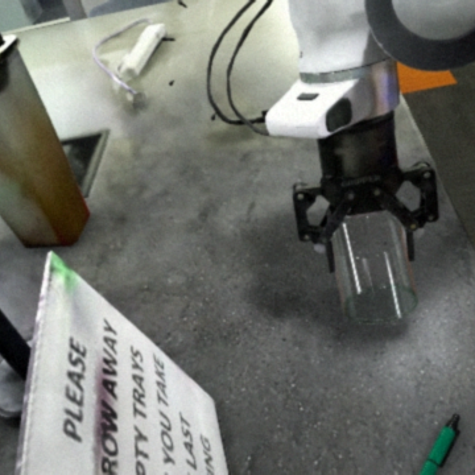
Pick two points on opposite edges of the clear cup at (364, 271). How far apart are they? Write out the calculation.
Physical size ≈ 7.5 cm
Opposite edges: (336, 278), (408, 261)
Size in the image = sqrt((408 - 336)^2 + (278 - 261)^2) = 74 px
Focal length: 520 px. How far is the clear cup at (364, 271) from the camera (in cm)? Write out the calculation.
Depth = focal length * physical size / size in the image = 520 * 7.5 / 74 = 52.7 cm
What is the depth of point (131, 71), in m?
1.232
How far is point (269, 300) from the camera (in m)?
0.643
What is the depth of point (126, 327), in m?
0.442
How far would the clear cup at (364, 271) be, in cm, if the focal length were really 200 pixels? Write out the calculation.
Depth = focal length * physical size / size in the image = 200 * 7.5 / 74 = 20.3 cm
